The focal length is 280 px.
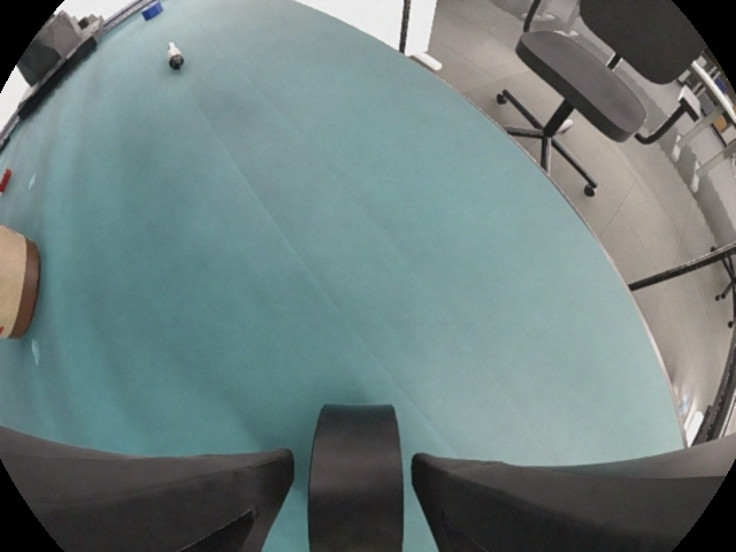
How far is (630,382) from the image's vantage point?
9.0 centimetres

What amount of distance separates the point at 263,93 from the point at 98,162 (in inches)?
5.08

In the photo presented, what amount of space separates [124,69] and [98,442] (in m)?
0.318

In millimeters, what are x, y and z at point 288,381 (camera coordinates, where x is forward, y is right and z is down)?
(91, -28, 37)

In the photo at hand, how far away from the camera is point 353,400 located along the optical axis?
0.296 ft

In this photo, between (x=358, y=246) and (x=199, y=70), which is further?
(x=199, y=70)

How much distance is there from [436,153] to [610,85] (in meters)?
1.058

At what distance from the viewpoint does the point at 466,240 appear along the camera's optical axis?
0.106 meters

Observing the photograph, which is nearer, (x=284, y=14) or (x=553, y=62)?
(x=284, y=14)

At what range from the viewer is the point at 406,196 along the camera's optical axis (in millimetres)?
110

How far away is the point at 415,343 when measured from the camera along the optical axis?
0.314ft

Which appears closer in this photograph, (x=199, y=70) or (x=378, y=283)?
(x=378, y=283)

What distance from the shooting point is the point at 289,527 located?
0.076 metres

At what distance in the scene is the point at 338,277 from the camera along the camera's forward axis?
10.1 cm

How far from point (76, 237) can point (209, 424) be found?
14.3 cm

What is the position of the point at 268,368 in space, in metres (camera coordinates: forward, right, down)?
(0.092, -0.035, 0.033)

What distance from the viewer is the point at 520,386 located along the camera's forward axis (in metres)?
0.091
